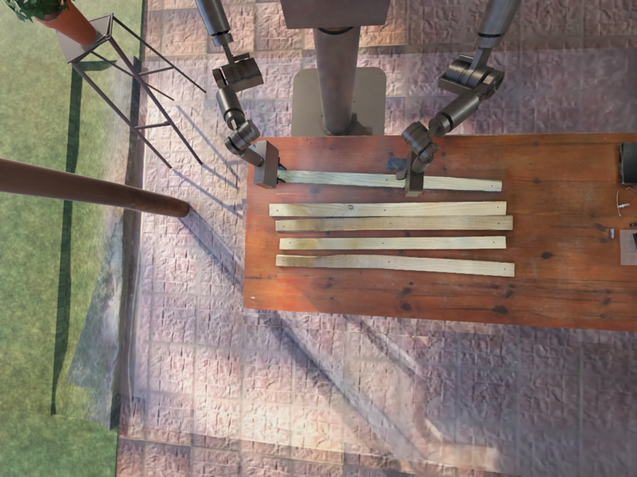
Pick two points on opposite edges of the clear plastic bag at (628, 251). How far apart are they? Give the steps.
Actual size: about 13.1 cm
Endpoints: (628, 229), (628, 265)
Apparent size = 265 - 229 = 36 px
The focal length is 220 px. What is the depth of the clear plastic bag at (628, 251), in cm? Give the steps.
Distance from the camera = focal length * actual size / apparent size = 220 * 13.1 / 36 = 80.1 cm
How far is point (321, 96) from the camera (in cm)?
99.6
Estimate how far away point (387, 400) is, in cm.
160.5
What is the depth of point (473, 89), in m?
0.596
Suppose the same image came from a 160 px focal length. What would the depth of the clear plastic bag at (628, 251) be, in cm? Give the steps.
Distance from the camera = focal length * actual size / apparent size = 160 * 13.1 / 36 = 58.2 cm
